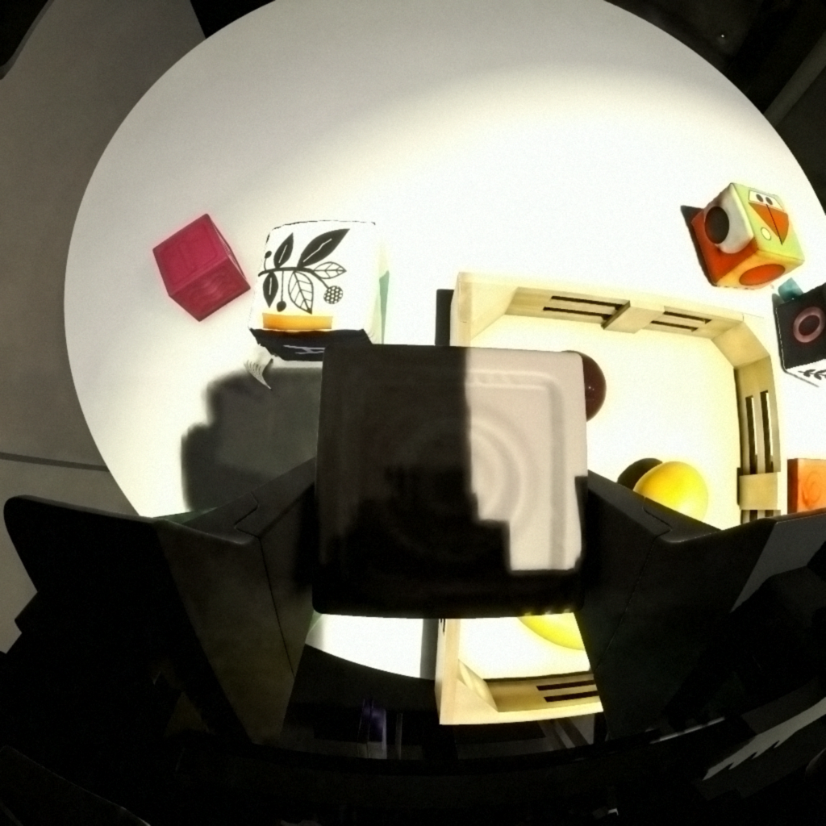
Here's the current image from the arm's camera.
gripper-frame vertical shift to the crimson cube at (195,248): 3 inches up
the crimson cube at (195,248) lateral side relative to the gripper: left
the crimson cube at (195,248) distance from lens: 11 inches
